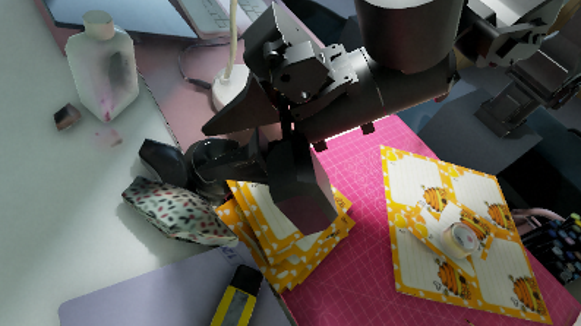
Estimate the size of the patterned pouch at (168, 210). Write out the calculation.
Actual size ≈ 10.8 cm
Edge pixels: (121, 195), (234, 232)
Apparent size = √((234 - 121)² + (232 - 195)²) = 119 px
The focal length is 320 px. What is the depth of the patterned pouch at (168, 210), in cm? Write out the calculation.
Distance = focal length · actual size / apparent size = 320 · 10.8 / 119 = 29.0 cm
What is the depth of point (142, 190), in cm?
29.4
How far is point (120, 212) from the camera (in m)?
0.296
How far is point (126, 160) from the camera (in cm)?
33.1
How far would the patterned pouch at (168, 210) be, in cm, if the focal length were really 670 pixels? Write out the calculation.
Distance = focal length · actual size / apparent size = 670 · 10.8 / 119 = 60.8 cm
